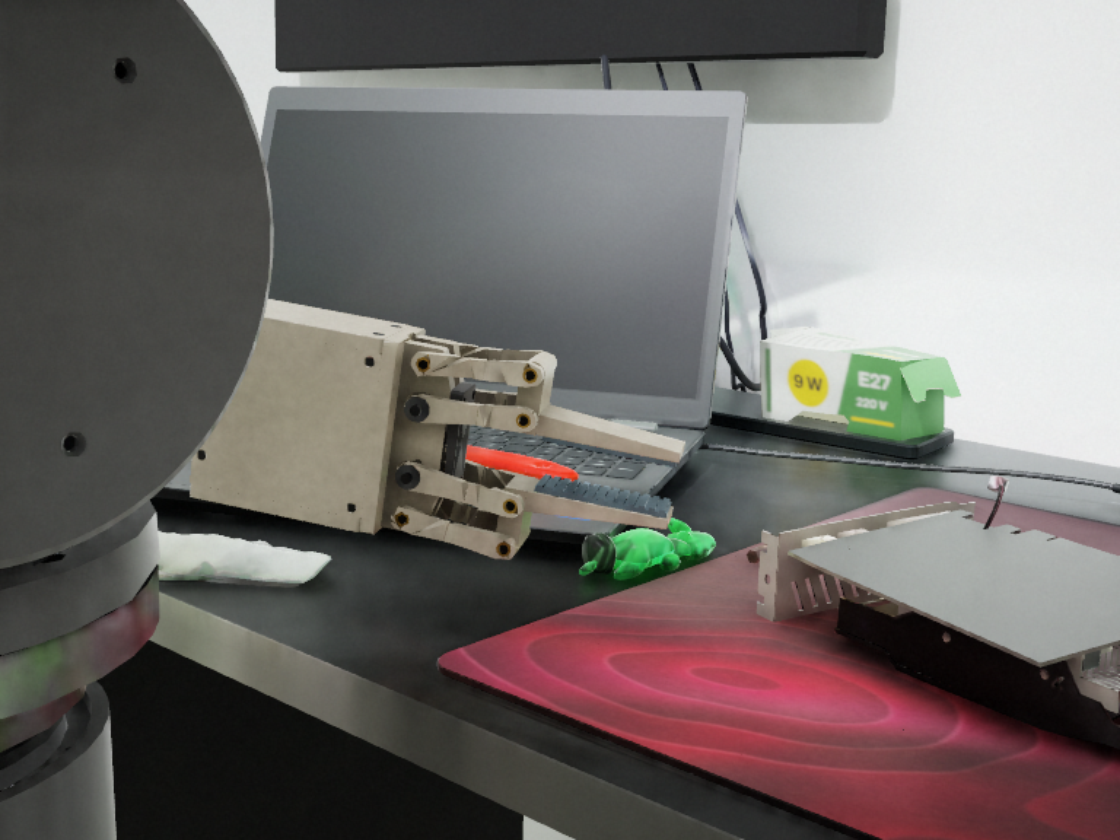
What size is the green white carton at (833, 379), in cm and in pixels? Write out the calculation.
True span ≈ 13.0 cm
Edges: (759, 367), (944, 399)
Span in pixels = √((944 − 759)² + (399 − 367)²) = 188 px
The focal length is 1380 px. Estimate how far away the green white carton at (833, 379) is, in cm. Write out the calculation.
Depth = focal length × true span ÷ span in pixels = 1380 × 13.0 ÷ 188 = 95.4 cm
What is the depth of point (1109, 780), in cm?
44.8
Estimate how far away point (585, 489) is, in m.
0.561
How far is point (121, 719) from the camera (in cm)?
98.2
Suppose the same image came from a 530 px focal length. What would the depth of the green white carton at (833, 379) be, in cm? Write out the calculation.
Depth = focal length × true span ÷ span in pixels = 530 × 13.0 ÷ 188 = 36.6 cm
